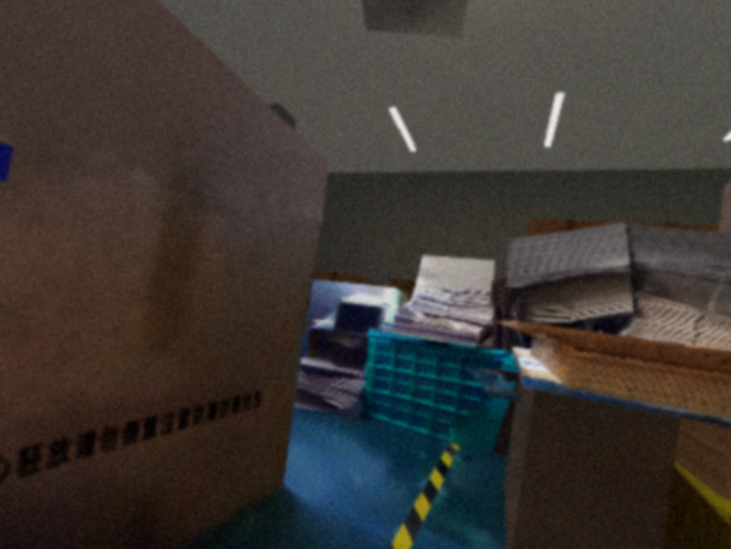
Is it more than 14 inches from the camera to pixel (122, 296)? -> yep
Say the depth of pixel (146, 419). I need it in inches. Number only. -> 21
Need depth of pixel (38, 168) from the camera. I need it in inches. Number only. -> 16
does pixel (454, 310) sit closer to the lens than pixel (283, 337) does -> nope
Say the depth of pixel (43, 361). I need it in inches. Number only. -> 17
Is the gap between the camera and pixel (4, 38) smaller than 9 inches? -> nope
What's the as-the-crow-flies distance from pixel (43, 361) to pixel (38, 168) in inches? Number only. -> 9
